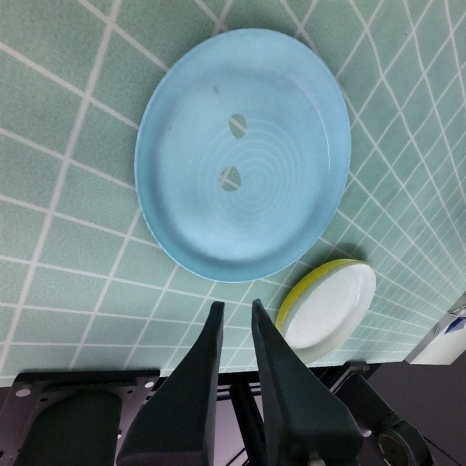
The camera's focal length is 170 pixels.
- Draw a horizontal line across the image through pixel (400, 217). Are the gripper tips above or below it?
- below
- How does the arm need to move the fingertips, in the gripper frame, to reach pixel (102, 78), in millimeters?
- 79 millimetres left, 139 millimetres up, 37 millimetres forward
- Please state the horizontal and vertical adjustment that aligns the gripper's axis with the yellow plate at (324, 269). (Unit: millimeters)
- 114 millimetres right, 35 millimetres down
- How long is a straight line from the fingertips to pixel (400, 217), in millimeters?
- 306 millimetres
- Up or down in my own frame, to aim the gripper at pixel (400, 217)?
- up
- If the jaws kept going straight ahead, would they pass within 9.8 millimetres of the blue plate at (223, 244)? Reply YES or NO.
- NO
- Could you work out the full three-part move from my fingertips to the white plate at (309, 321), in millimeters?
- 114 millimetres right, 133 millimetres down, 104 millimetres forward
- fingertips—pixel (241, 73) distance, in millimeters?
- 162 millimetres
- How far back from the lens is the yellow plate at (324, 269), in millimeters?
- 224 millimetres
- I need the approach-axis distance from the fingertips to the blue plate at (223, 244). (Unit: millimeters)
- 61 millimetres
